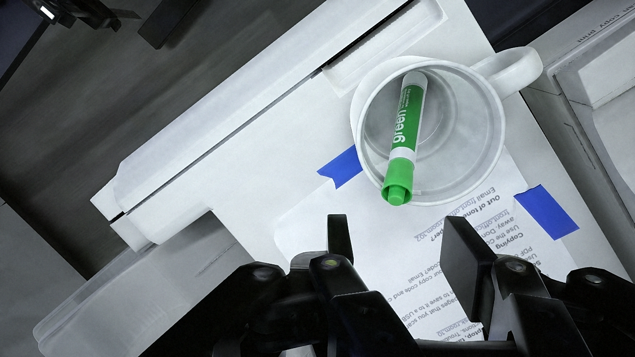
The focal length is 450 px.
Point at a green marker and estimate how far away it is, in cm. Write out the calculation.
Location: (402, 136)
Edges: (396, 118), (421, 122)
Size in pixels = sqrt((421 - 396)^2 + (122 - 118)^2) = 25 px
Physical size: about 1.7 cm
Distance from the camera = focal length * physical size / size in pixels = 450 * 1.7 / 25 = 30.6 cm
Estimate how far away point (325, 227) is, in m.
0.41
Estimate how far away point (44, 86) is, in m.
1.35
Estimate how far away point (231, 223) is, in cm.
40.8
